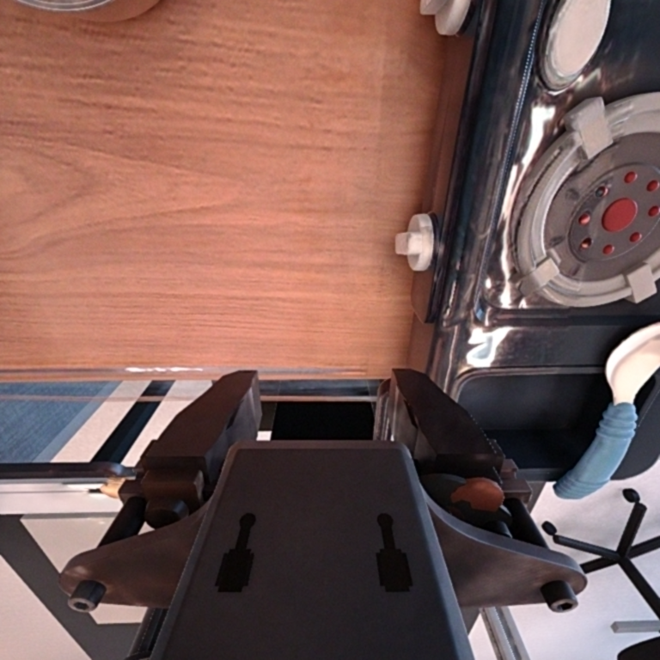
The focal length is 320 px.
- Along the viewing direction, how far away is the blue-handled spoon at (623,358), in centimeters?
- 15.9 centimeters or so.
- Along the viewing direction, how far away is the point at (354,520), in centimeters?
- 3.7 centimeters or so.
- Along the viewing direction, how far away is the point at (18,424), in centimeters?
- 37.3 centimeters or so.
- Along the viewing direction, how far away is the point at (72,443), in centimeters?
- 116.1 centimeters or so.
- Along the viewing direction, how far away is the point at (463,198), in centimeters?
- 12.9 centimeters or so.
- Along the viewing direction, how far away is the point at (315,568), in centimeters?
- 3.2 centimeters or so.
